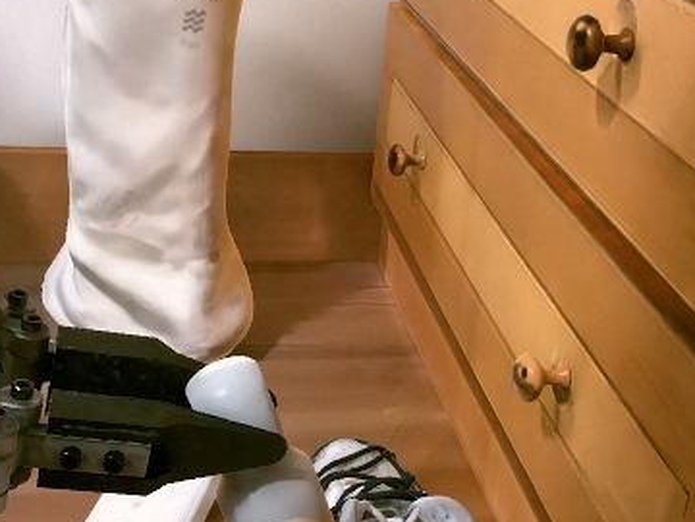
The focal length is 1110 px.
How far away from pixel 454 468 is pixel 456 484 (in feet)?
0.068

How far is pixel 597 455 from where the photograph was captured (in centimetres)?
61.0

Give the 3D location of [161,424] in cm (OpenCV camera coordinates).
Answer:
(-4.4, 3.9, 26.9)

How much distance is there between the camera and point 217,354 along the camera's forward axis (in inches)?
38.96

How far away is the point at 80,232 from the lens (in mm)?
964

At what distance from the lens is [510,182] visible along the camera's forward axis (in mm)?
749

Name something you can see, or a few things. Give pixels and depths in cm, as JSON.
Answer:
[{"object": "tall white column", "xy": [161, 103], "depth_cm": 90.1}]

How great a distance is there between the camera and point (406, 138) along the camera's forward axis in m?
1.027

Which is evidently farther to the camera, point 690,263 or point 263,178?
point 263,178

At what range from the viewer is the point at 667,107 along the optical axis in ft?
1.723

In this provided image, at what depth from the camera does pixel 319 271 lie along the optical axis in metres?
1.224

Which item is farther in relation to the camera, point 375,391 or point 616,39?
point 375,391

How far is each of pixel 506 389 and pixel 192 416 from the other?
0.508 meters

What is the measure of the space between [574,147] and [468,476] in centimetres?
36.0

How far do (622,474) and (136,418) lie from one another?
37.3 centimetres

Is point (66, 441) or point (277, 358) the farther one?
point (277, 358)

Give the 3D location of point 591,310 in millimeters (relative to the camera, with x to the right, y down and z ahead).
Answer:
(137, 28, 618)

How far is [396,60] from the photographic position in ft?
3.495
